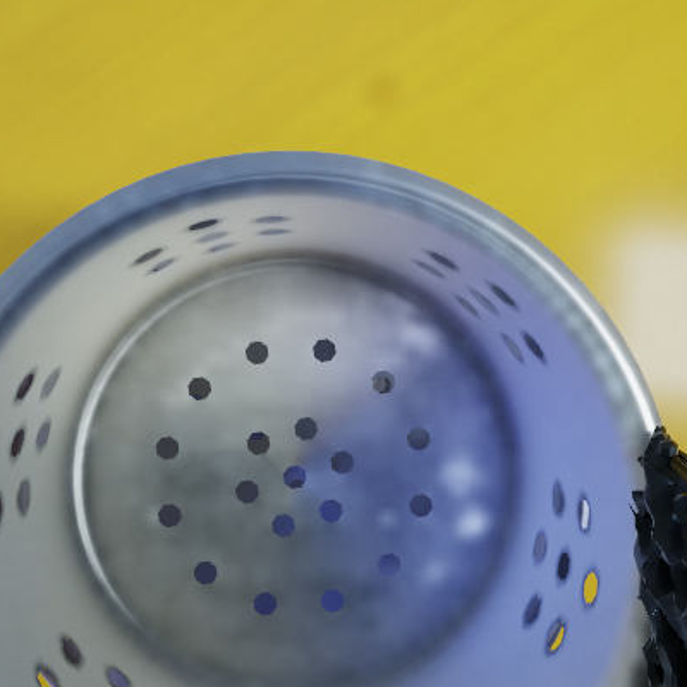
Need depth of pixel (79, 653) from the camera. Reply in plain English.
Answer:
That's 4.4 inches.
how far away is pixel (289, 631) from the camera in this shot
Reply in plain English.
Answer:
I'd say 5.0 inches.
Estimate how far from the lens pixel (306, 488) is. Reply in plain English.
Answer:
I'd estimate 4.9 inches.
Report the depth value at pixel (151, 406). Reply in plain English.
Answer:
It's about 4.9 inches away.
